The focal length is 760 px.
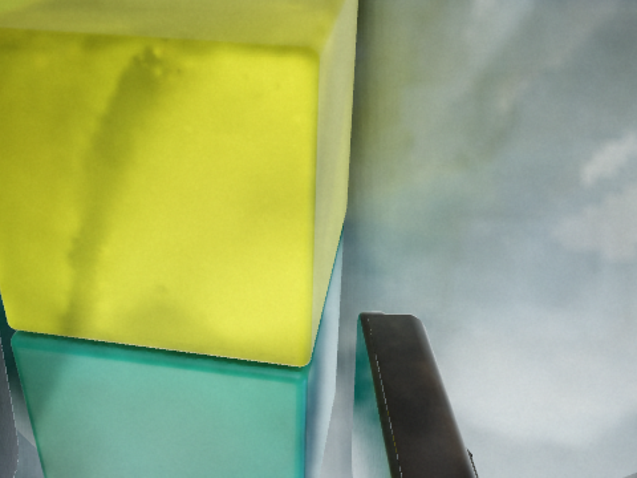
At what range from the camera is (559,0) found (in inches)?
3.01

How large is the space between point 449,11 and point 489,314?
39 millimetres

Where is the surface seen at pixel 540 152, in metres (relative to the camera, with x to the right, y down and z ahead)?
(0.025, -0.010, 0.085)

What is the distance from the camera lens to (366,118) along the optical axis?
0.282 feet

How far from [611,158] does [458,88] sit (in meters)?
0.02

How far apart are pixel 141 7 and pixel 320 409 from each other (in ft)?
0.16

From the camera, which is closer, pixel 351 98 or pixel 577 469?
pixel 351 98

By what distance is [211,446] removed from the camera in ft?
0.24

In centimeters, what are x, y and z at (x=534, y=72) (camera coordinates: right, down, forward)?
(2.3, -1.7, 8.0)

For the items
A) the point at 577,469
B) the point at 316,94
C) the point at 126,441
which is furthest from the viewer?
the point at 577,469

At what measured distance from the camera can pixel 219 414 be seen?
7.2 centimetres

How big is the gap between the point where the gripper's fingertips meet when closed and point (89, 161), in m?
0.04

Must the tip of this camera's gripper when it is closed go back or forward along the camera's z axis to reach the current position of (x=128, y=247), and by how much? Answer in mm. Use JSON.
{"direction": "back", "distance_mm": 24}

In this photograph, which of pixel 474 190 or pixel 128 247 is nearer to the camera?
pixel 128 247

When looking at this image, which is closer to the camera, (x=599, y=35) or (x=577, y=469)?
(x=599, y=35)

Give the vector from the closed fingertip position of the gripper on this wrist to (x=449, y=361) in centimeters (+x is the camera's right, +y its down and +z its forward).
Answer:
(3.4, 0.1, 1.5)

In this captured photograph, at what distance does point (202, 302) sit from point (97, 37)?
0.02m

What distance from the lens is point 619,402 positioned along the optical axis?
102 mm

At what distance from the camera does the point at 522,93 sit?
0.08m

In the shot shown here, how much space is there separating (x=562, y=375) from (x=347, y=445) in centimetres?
3.3

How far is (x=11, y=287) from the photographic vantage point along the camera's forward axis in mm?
67

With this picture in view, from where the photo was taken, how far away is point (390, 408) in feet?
0.22

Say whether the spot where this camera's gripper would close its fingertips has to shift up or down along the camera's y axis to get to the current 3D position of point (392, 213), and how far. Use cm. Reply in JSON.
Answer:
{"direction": "up", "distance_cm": 1.9}

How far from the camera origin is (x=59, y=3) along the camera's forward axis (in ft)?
0.20

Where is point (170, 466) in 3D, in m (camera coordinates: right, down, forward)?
(-0.015, 0.023, 0.077)

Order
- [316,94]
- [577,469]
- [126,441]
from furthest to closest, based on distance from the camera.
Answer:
[577,469] → [126,441] → [316,94]
